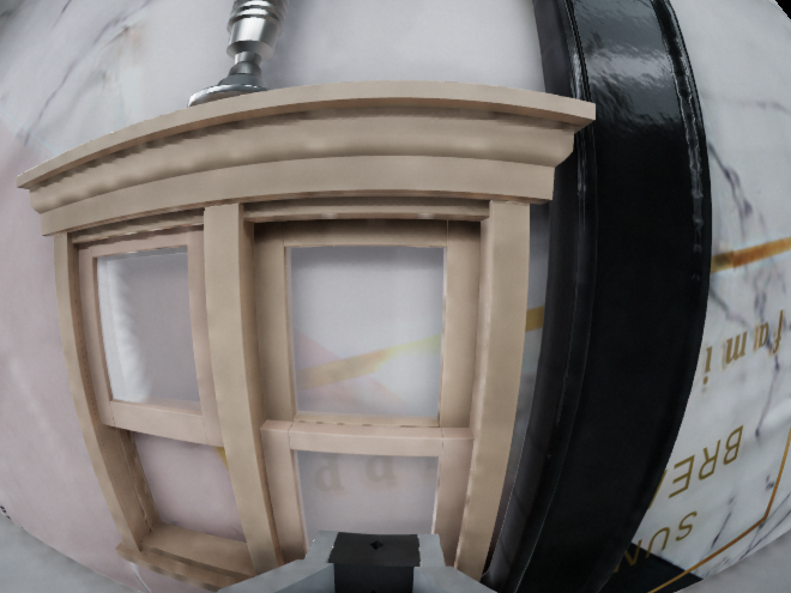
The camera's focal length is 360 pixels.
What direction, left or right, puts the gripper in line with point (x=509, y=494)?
Right.

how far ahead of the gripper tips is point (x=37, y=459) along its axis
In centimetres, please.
Approx. 3.0 cm.

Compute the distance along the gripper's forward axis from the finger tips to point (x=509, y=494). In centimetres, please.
About 2.5 cm.

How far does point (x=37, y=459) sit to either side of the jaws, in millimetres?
From here, 184 mm to the left.

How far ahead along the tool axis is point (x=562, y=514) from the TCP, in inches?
0.3 in.

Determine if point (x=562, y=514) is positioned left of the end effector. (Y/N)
N

